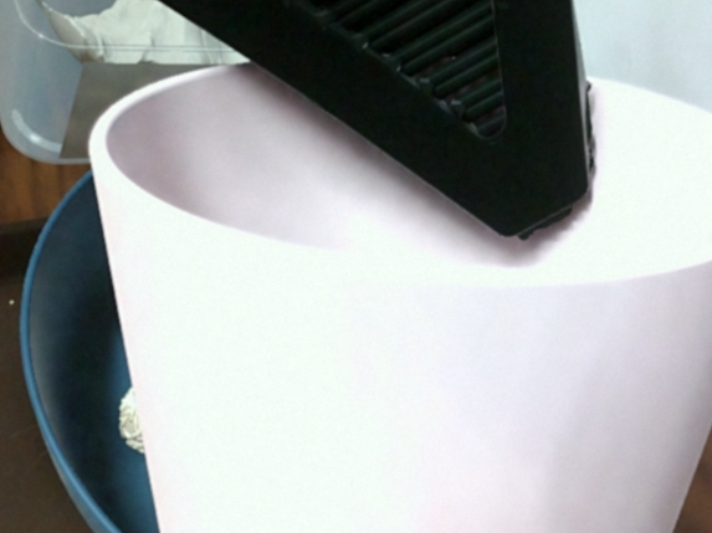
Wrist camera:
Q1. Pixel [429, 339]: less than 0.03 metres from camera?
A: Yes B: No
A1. B: No

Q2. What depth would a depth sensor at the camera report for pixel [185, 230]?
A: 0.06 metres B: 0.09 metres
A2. B: 0.09 metres

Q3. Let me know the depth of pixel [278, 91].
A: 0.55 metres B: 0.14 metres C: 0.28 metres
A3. B: 0.14 metres

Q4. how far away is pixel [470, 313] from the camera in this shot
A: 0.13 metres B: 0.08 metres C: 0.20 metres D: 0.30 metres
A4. B: 0.08 metres

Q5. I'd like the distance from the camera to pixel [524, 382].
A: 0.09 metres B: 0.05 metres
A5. A: 0.09 metres

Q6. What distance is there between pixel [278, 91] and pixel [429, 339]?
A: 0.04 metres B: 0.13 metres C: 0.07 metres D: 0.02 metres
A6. C: 0.07 metres

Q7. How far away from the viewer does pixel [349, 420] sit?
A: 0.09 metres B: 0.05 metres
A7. A: 0.09 metres

